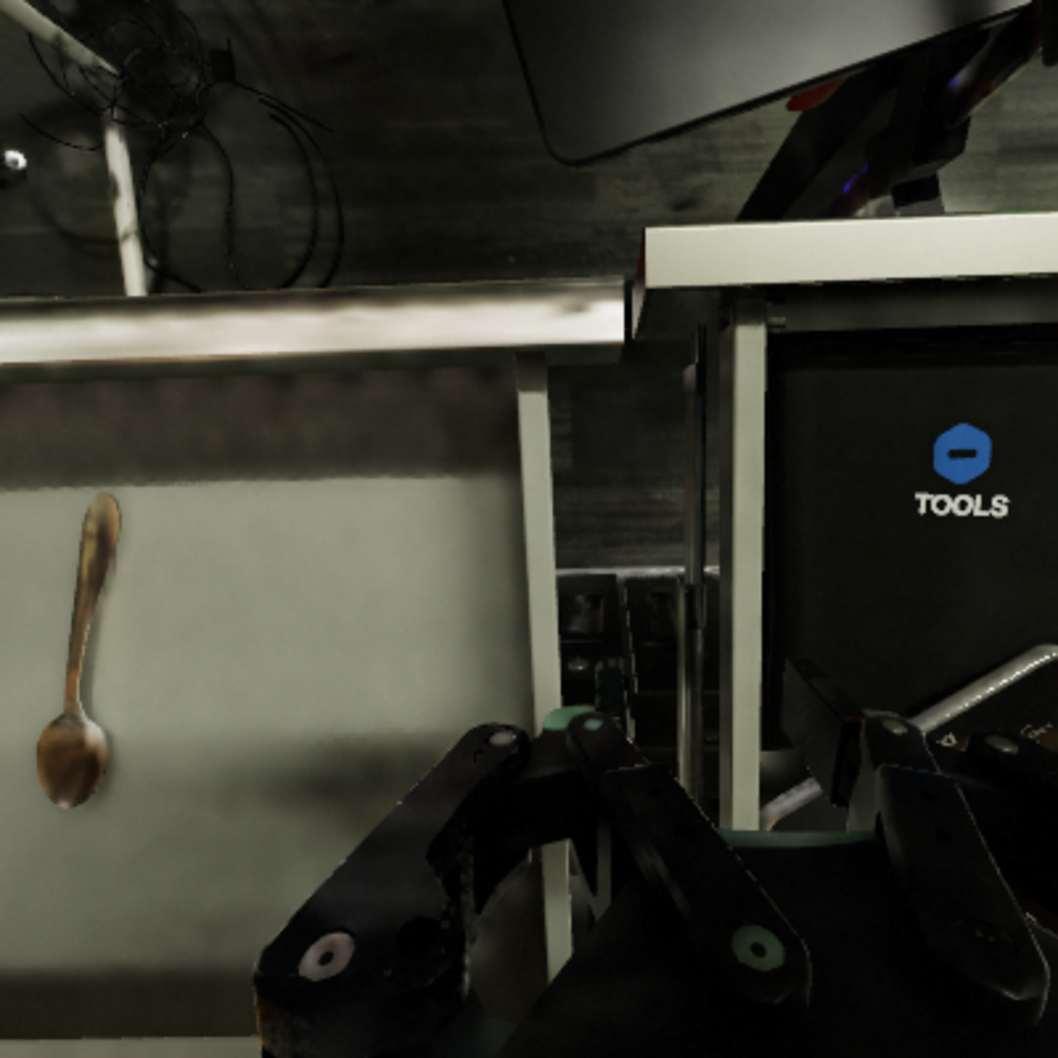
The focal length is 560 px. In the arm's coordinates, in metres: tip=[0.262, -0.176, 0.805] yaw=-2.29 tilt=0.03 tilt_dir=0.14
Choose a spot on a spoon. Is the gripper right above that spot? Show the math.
Spoon: at (62, 763)
Where the gripper would land: (622, 478)
Error right in the image ~ -0.294 m
Error up in the image ~ -0.088 m
Image right, in the arm's axes = (cos(yaw), sin(yaw)) = (cos(-2.29), sin(-2.29)) = (-0.659, -0.752)
Image up, in the arm's axes = (-sin(yaw), cos(yaw)) = (0.752, -0.659)
Move = error right * image right + error up * image up = -0.294 * (-0.659, -0.752) + (-0.088) * (0.752, -0.659) = (0.128, 0.279) m
New position = tip + move = (0.262, -0.176) + (0.128, 0.279) = (0.390, 0.103) m
Length of the move = sqrt(0.128**2 + 0.279**2) = 0.307 m
Lined up (within 0.02 m)? 0.307 >= 0.02, so no
